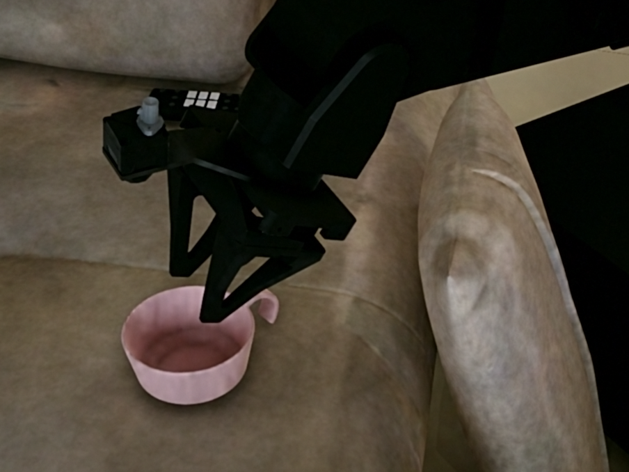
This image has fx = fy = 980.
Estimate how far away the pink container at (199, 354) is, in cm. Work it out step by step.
True span ≈ 8.1 cm
Edge pixels: (123, 345), (251, 345)
Apparent span = 251 - 123 = 128 px
Depth = focal length * true span / apparent span = 980 * 8.1 / 128 = 62.0 cm
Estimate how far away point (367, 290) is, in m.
0.736
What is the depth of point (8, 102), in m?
0.915
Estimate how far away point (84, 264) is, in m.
0.740
